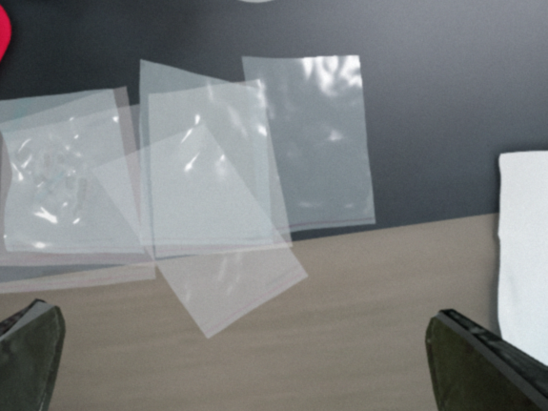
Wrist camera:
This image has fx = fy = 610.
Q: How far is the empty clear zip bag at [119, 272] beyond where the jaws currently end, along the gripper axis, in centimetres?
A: ~13.3 cm
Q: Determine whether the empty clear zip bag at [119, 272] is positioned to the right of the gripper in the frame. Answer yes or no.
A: no
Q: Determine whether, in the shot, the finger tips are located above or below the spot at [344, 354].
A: above
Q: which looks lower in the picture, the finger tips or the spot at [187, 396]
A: the spot at [187, 396]
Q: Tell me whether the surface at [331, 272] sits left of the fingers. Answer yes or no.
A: no
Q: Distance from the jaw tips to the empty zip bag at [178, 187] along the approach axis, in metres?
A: ~0.161 m
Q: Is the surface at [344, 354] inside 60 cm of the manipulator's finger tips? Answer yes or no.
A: yes
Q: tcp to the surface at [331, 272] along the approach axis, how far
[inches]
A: ~5.7 in
